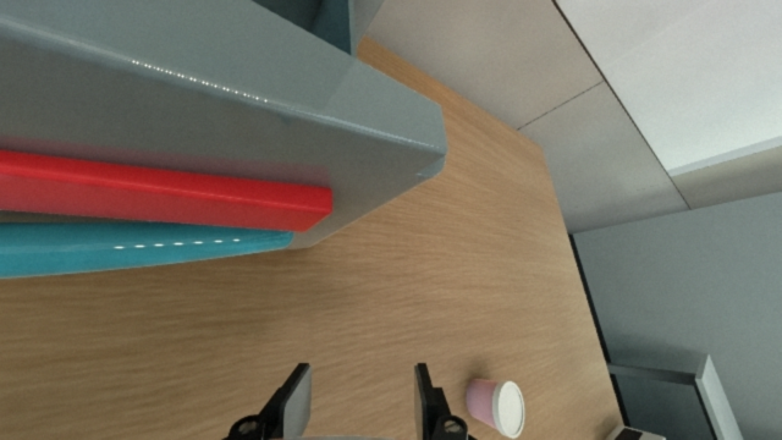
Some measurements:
[INFO] gripper translation to the spot at (183, 390): 130 mm left; 18 mm down; 29 mm forward
[INFO] fingertip plane to the spot at (235, 416): 43 mm
[INFO] offset from gripper axis to the spot at (235, 416): 101 mm left; 45 mm down
[INFO] gripper line-up move for the spot at (513, 430): 161 mm right; 136 mm down
